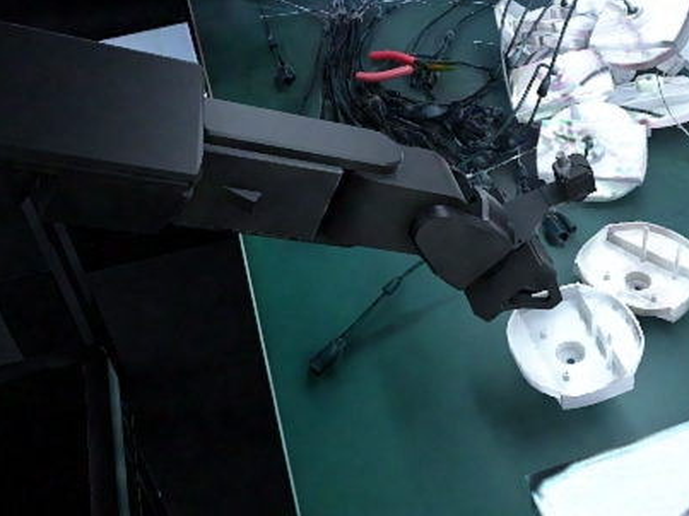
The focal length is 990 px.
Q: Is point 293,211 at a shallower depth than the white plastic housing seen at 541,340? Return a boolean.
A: true
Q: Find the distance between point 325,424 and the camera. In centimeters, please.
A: 85.2 centimeters
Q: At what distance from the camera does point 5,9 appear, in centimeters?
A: 221.2 centimeters
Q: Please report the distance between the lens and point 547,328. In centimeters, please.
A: 83.4 centimeters
